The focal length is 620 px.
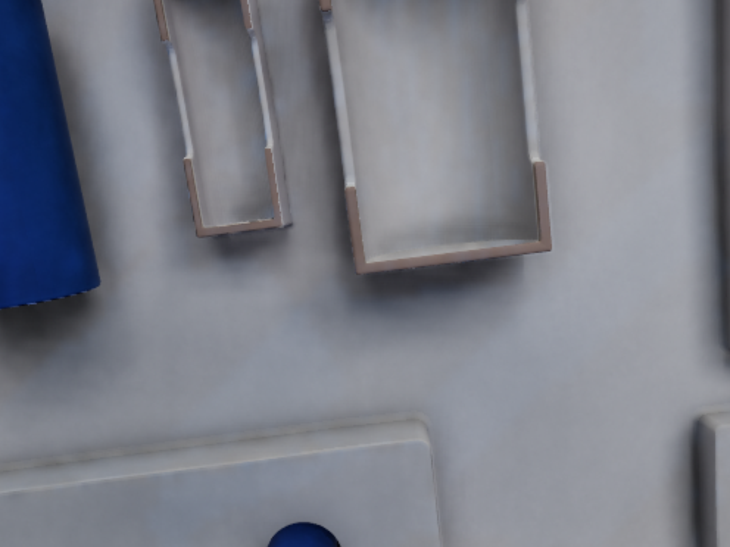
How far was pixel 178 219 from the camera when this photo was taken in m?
0.142

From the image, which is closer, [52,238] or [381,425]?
[52,238]

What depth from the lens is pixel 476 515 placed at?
0.491 feet

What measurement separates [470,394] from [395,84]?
0.236 ft

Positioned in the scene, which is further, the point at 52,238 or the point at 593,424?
the point at 593,424

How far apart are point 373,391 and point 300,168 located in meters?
0.054

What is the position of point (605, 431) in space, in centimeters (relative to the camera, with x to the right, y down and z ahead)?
(5.8, 3.8, 14.7)

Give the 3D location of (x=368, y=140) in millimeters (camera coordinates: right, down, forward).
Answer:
(1, -27, 133)

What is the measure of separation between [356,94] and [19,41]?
0.204 ft

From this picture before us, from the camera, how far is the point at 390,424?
14.4 centimetres

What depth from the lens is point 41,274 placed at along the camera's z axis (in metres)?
0.115

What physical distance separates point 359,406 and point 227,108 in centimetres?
7.4

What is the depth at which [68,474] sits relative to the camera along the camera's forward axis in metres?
0.139

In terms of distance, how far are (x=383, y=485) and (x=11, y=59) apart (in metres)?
0.110

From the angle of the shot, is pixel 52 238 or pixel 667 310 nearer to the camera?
pixel 52 238

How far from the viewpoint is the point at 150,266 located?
0.143 metres

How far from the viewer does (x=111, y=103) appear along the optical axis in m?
0.139

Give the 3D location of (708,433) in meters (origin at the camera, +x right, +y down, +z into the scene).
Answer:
(0.079, 0.037, 0.141)

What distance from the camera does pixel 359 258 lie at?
122mm

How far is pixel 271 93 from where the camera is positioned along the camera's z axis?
0.448 feet

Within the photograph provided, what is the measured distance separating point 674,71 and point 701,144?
0.017 metres
